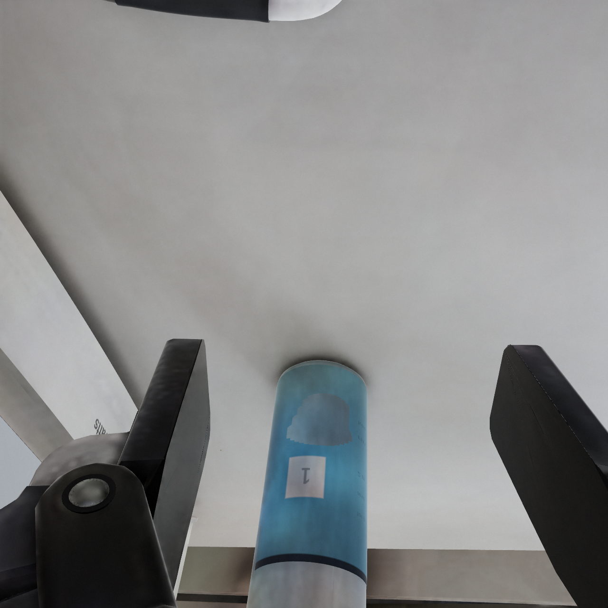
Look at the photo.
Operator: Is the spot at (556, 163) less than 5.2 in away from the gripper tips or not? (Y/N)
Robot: N
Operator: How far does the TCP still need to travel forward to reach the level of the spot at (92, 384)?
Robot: Around 7.9 in forward.
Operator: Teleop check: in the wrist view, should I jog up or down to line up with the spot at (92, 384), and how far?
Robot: A correction of 5.9 in down.
